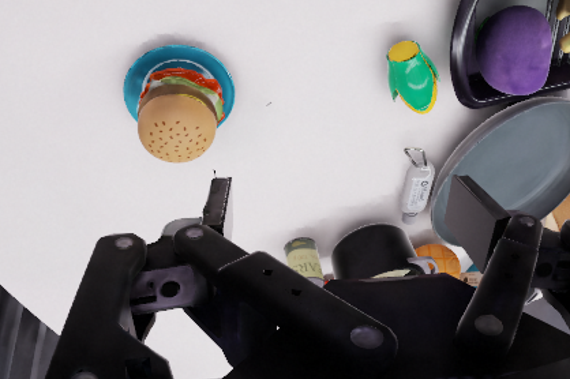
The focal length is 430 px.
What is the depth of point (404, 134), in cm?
42.9
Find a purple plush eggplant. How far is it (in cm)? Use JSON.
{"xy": [502, 38], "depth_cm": 31.3}
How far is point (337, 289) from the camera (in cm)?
9.2
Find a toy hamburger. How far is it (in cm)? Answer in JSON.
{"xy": [172, 105], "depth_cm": 31.5}
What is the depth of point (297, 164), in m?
0.444
